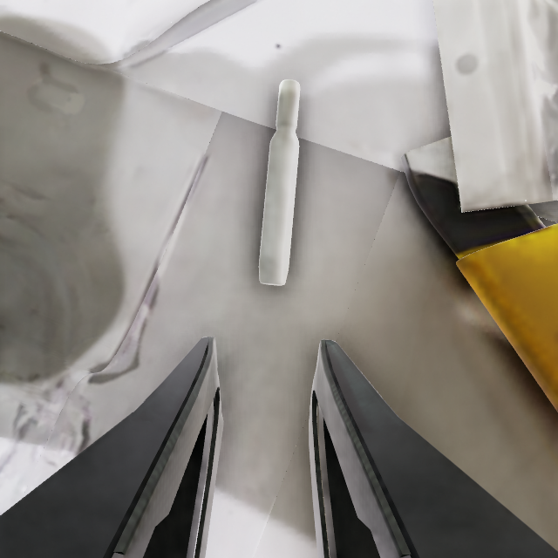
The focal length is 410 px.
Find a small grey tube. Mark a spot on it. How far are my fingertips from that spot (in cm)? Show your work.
Where the fingertips would meet: at (264, 360), depth ≈ 10.1 cm
Small grey tube: at (287, 101), depth ≈ 11.7 cm
Ahead = object depth − fingertip depth = 11.7 − 10.1 = 1.6 cm
Right of the fingertips ≈ 0.6 cm
Down from the fingertips ≈ -7.1 cm
Total distance = √(ahead² + right² + down²) = √(1.6² + 0.6² + (-7.1)²) = 7.3 cm
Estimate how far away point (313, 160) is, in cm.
12.5
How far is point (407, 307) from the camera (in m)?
0.123
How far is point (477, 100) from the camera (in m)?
0.114
